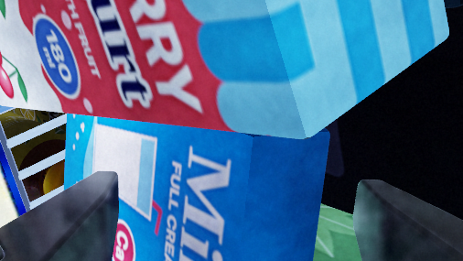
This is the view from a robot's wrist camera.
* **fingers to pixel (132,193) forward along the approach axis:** 1.8 centimeters
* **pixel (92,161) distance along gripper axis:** 3.4 centimeters
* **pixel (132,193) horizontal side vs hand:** left
